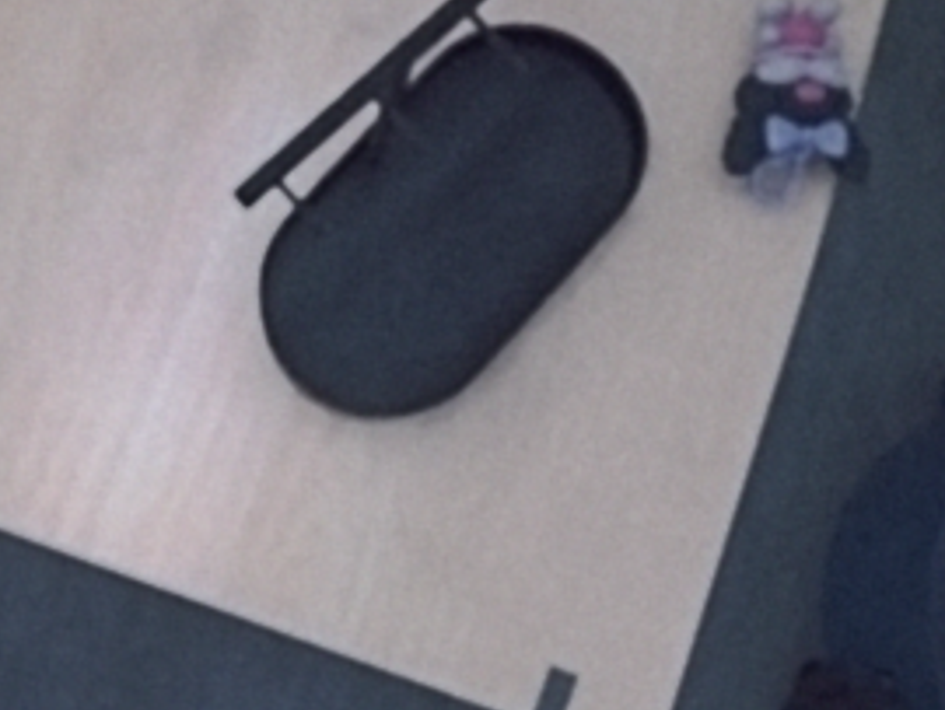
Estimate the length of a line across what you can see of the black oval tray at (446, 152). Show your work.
True size ≈ 30.2 cm
Edges: (269, 357), (605, 59)
Size in pixels = √((605 − 269)² + (357 − 59)²) = 449 px
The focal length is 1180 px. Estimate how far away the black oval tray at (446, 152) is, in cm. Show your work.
Distance = focal length × true size / size in pixels = 1180 × 30.2 / 449 = 79.4 cm
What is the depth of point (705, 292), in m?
0.785
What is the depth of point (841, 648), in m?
1.290
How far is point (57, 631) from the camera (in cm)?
133.8
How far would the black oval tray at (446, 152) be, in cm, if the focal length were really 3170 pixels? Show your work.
Distance = focal length × true size / size in pixels = 3170 × 30.2 / 449 = 213.2 cm
